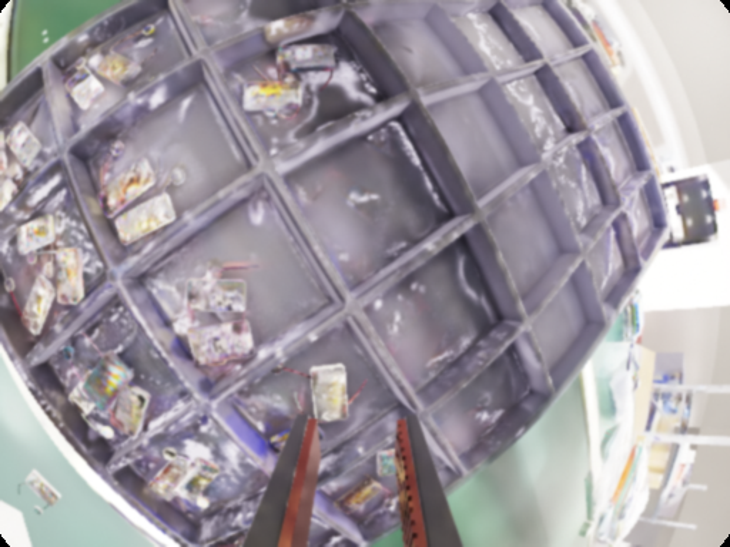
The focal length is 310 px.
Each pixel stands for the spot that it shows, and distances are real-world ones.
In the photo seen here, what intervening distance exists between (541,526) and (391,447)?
598 millimetres

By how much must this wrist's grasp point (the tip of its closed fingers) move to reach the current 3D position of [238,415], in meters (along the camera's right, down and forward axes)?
(-0.061, 0.009, 0.034)

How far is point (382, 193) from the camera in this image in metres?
0.15

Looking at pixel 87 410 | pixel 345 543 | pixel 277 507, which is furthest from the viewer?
pixel 345 543

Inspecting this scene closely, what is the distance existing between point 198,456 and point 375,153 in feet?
0.62

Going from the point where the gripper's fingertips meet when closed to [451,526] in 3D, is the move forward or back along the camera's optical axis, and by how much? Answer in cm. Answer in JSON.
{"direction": "back", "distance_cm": 4.7}

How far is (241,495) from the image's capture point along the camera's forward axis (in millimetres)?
139

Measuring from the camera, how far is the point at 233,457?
138 mm

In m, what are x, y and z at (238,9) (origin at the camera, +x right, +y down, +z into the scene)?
(-0.075, -0.157, 0.125)

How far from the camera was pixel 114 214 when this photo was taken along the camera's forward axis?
112mm

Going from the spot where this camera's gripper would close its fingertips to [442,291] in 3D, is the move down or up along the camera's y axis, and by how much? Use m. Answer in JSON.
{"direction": "up", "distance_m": 0.053}

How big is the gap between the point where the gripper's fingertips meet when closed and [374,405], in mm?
58

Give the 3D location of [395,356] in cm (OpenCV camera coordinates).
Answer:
(1.6, 4.5, 16.1)

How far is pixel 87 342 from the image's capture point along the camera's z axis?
0.11 m

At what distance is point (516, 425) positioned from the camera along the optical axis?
172 millimetres

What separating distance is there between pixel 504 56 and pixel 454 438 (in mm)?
291

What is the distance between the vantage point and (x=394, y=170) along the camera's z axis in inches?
6.05

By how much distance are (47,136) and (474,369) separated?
0.28 m

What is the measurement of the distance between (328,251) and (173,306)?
8.0cm

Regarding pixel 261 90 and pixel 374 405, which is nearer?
pixel 261 90

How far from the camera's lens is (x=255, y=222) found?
0.445 feet

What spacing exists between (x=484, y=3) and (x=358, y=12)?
13.0 cm

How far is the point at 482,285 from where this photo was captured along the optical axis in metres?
0.17

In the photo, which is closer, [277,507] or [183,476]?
[277,507]

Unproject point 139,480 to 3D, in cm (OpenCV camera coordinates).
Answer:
(-12.9, 11.8, 11.4)

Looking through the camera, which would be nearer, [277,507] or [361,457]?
[277,507]

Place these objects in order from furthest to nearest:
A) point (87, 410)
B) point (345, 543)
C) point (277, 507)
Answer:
point (345, 543) > point (87, 410) > point (277, 507)
